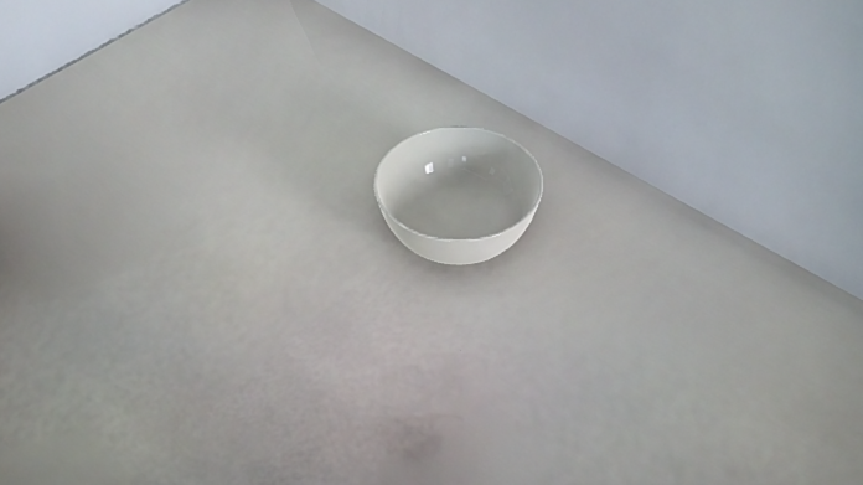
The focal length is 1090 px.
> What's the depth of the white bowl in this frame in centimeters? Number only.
83.6
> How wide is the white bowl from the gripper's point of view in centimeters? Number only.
12.0
